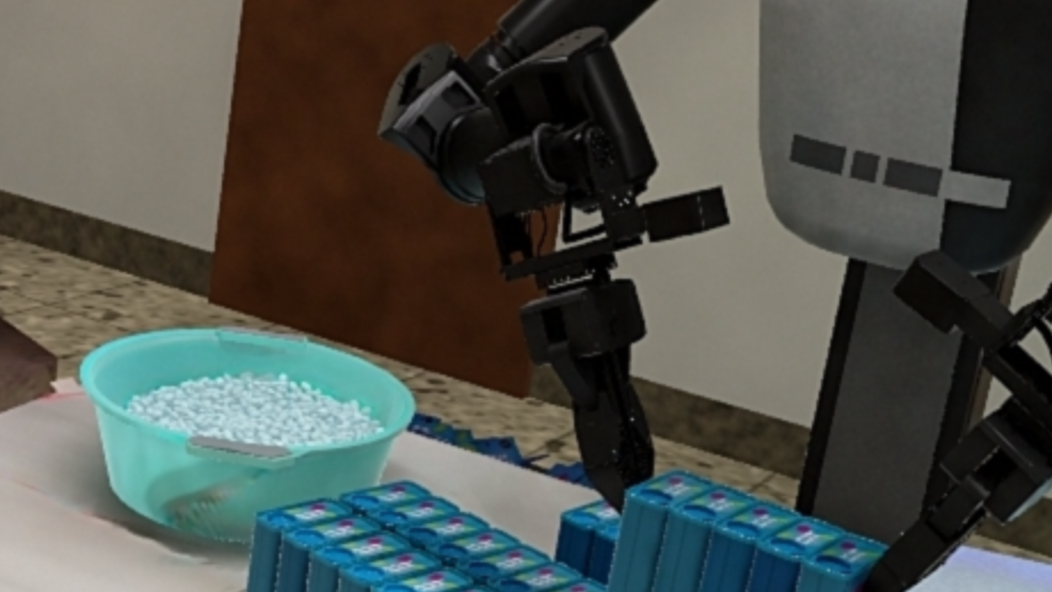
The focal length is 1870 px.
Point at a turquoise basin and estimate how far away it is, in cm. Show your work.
Location: (261, 478)
Edge pixels: (101, 434), (402, 434)
Size in pixels = 402 - 101 = 301 px
True size ≈ 27.5 cm
Distance = focal length × true size / size in pixels = 1870 × 27.5 / 301 = 170.8 cm
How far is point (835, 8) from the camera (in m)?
1.535
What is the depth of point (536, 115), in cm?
137.9
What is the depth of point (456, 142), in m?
1.555
